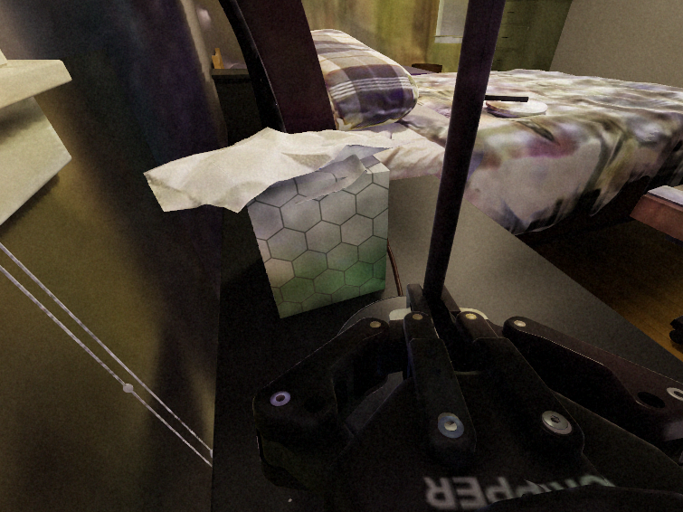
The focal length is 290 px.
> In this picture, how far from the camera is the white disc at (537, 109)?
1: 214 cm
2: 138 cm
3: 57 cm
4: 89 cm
4: 89 cm
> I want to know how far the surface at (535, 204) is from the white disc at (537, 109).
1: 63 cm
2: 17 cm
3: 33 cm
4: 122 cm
3: 33 cm
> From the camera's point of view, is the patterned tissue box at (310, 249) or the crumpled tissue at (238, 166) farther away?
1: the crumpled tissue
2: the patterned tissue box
2: the patterned tissue box
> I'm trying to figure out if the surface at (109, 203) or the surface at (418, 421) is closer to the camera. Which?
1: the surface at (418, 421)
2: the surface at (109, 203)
1: the surface at (418, 421)
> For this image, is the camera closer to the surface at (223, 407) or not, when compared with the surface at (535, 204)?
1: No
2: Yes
2: Yes
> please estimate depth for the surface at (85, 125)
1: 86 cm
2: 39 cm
2: 39 cm
